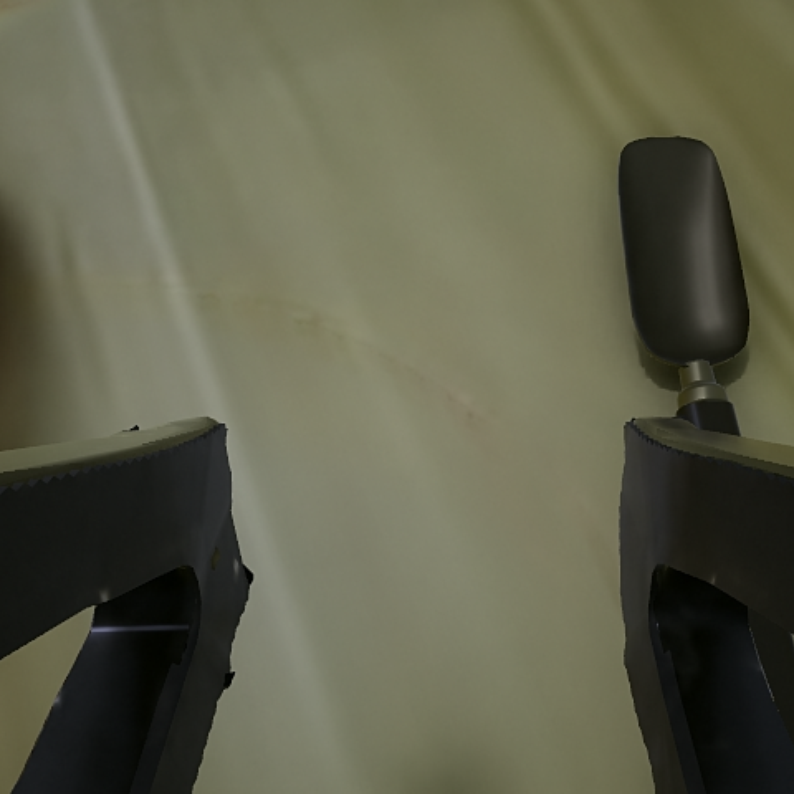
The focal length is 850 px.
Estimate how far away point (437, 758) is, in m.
0.13
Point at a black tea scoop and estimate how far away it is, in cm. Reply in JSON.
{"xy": [662, 257], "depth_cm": 16.0}
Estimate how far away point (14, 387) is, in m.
0.16
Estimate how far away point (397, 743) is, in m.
0.13
